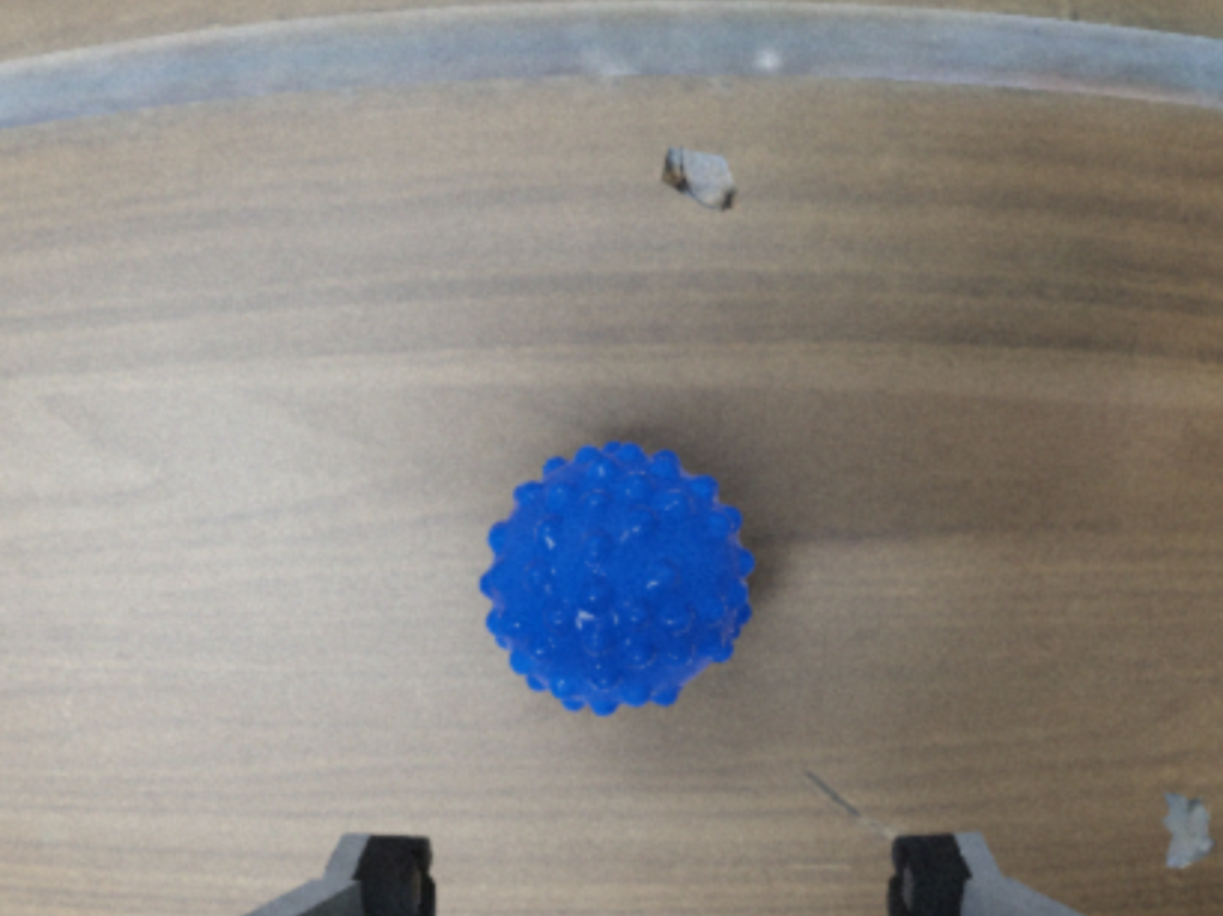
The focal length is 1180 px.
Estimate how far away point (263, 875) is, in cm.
32.6
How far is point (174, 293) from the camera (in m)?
0.274
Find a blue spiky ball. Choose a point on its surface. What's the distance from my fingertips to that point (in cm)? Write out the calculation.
Where the fingertips would meet: at (662, 869), depth ≈ 19.6 cm
Blue spiky ball: at (627, 562), depth ≈ 24.1 cm
Ahead = object depth − fingertip depth = 24.1 − 19.6 = 4.5 cm
Right of the fingertips ≈ -0.7 cm
Down from the fingertips ≈ -5.3 cm
Straight-line distance = √(ahead² + right² + down²) = √(4.5² + (-0.7)² + (-5.3)²) = 7.0 cm
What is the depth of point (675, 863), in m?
0.324
